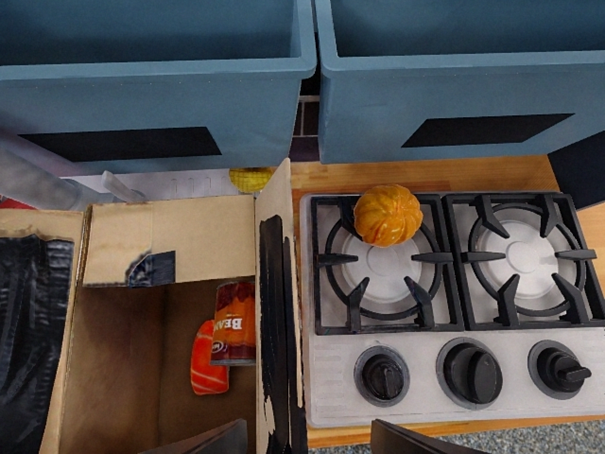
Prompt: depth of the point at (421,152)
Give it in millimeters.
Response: 247 mm.

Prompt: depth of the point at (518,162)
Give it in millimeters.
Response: 326 mm.

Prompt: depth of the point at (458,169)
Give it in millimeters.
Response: 321 mm.

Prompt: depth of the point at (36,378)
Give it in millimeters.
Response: 145 mm.

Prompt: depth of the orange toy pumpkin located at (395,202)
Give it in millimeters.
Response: 229 mm.

